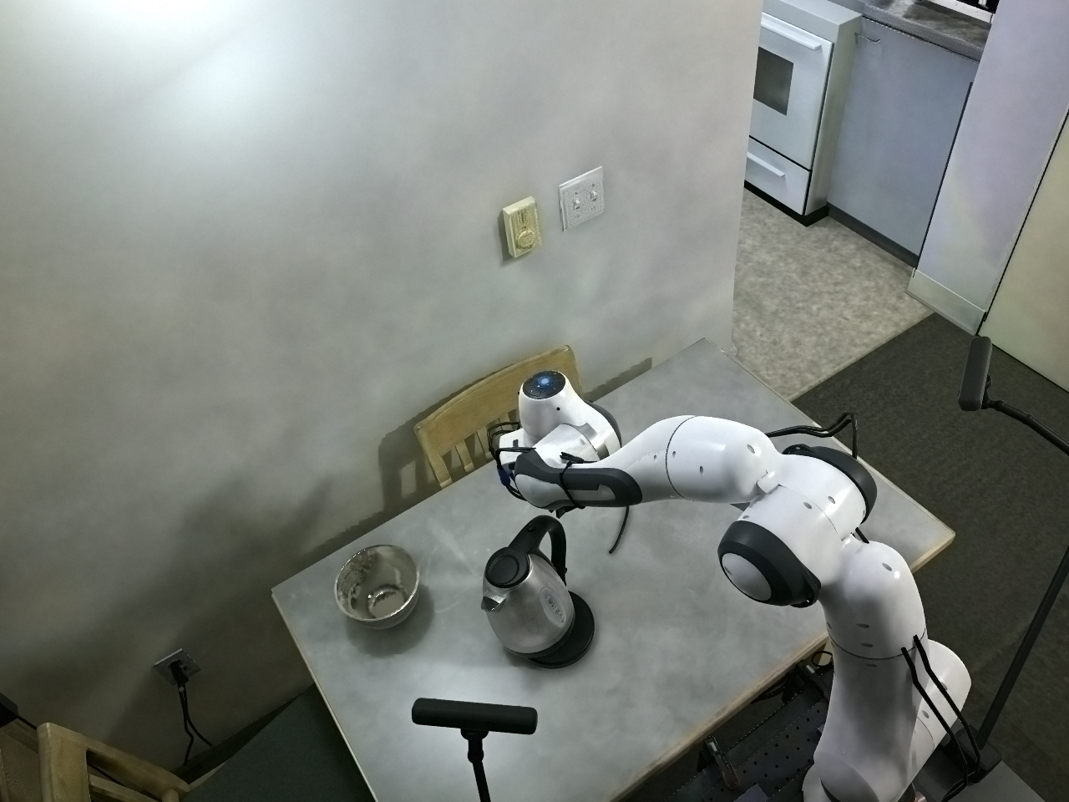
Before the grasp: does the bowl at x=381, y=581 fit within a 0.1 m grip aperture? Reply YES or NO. NO.
